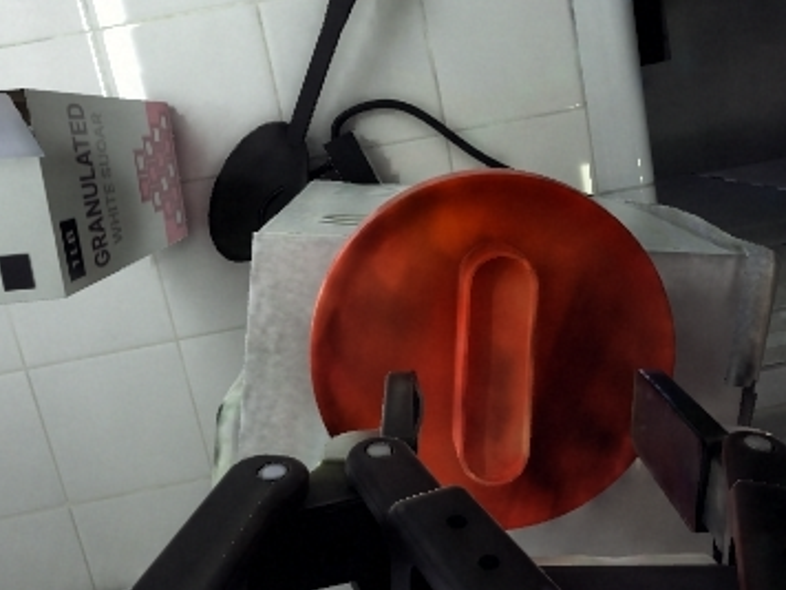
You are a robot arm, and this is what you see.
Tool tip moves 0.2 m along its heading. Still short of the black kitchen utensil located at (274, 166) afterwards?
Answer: Yes
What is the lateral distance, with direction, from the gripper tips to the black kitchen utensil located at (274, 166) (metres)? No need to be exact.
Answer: 0.12 m left
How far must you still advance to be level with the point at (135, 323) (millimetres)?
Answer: 296 mm
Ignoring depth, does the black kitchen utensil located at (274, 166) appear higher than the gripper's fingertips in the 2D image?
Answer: Yes
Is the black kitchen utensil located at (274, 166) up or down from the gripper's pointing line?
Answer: Up
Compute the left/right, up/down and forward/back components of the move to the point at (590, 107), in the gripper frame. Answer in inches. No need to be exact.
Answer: 4 in right, 3 in up and 12 in forward
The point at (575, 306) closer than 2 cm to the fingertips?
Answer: No
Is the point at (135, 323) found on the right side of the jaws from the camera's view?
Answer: No
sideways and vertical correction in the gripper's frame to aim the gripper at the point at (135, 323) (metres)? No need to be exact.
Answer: 0.23 m left and 0.08 m down
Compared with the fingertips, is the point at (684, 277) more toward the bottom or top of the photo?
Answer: Top
